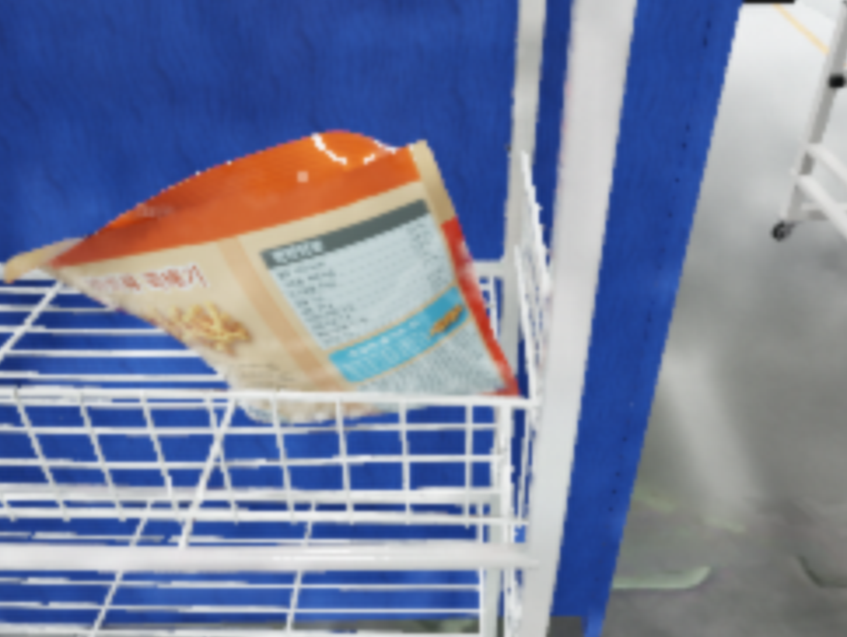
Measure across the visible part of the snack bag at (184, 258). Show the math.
Actual span ≈ 16.5 cm
Edges: (24, 254), (475, 267)
Span in pixels = sqrt((475 - 24)^2 + (267 - 254)^2) = 451 px
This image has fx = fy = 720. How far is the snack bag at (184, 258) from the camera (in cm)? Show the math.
Distance from the camera = focal length * actual span / span in pixels = 720 * 16.5 / 451 = 26.3 cm
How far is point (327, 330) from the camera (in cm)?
28.5
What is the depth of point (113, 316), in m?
0.647
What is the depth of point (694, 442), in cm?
127.8
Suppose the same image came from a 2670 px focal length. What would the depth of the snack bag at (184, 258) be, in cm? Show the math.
Distance from the camera = focal length * actual span / span in pixels = 2670 * 16.5 / 451 = 97.7 cm
